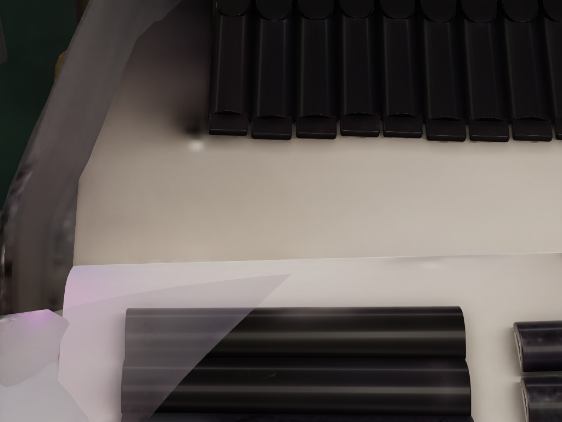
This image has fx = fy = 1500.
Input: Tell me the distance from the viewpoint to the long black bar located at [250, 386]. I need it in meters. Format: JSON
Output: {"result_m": 0.549}
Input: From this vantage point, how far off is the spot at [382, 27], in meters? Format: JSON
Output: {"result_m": 0.863}
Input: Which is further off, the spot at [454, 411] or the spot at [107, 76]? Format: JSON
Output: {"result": "spot at [107, 76]"}
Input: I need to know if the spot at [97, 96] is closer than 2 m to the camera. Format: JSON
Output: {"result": true}
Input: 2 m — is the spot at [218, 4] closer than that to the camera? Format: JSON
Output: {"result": true}
